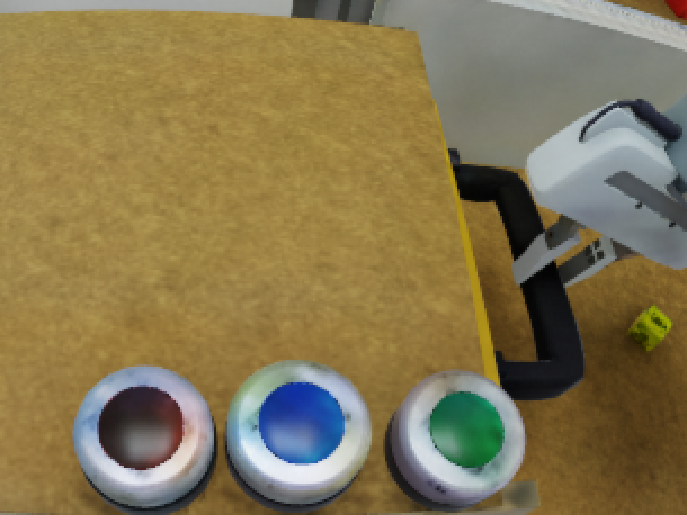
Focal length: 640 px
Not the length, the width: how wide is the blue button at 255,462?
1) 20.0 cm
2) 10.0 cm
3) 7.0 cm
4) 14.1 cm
3)
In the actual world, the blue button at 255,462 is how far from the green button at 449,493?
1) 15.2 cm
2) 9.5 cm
2)
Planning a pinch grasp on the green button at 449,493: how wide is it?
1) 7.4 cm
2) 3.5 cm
1)
